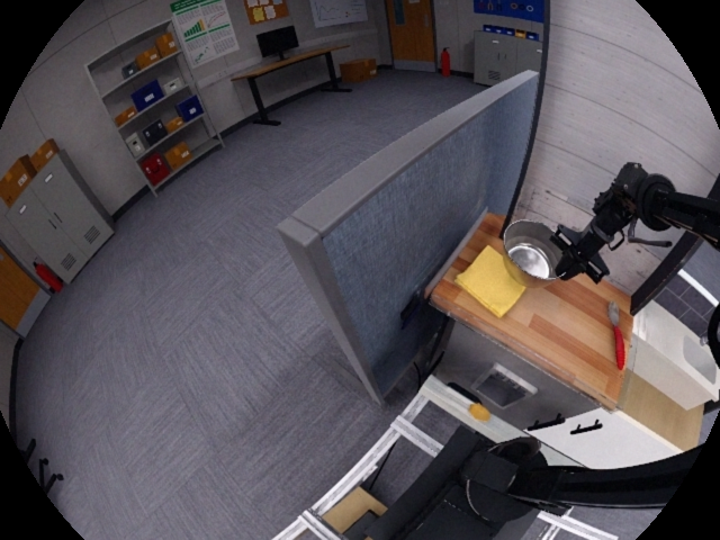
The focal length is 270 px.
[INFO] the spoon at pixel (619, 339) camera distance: 29.0 centimetres
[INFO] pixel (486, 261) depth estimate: 44.1 centimetres
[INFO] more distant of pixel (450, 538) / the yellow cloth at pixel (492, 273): the yellow cloth at pixel (492, 273)
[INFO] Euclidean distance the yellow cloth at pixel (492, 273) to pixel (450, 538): 40.4 centimetres
